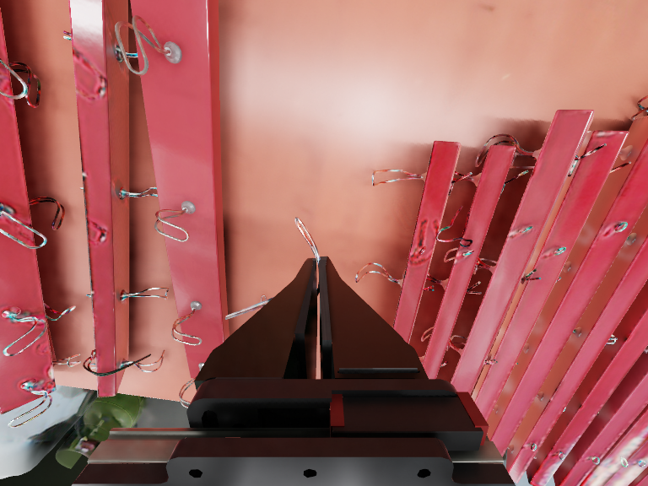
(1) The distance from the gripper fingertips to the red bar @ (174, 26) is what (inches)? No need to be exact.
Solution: 6 in
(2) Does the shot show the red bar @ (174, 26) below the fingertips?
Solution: no
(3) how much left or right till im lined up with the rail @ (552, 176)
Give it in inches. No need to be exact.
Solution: 5 in to the right
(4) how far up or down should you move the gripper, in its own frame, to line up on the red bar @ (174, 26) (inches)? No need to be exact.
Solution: 5 in up
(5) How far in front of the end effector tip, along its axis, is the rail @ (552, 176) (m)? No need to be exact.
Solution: 0.03 m
